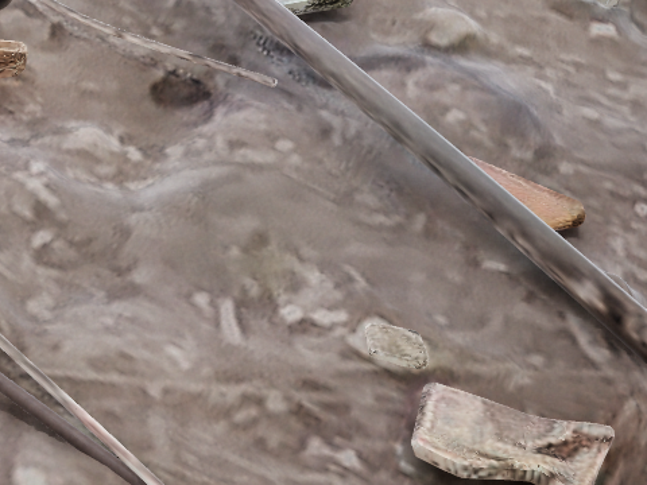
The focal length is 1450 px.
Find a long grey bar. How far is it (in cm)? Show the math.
Pixel: (498, 212)
Edges: (440, 180), (463, 154)
Span in the image = √((463 − 440)² + (180 − 154)²) = 35 px
Actual span ≈ 1.2 cm
Distance = focal length × actual span ÷ span in the image = 1450 × 1.2 ÷ 35 = 49.7 cm
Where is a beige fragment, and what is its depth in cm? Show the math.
Pixel: (485, 434)
Edges: (415, 421), (599, 467)
Span in the image = √((599 − 415)² + (467 − 421)²) = 190 px
Actual span ≈ 5.0 cm
Distance = focal length × actual span ÷ span in the image = 1450 × 5.0 ÷ 190 = 38.2 cm
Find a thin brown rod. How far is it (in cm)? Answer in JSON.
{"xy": [59, 429], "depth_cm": 38.5}
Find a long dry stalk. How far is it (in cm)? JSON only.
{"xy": [39, 377], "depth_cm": 40.1}
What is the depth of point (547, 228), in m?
0.481
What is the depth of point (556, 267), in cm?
46.9
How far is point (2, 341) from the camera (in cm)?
41.6
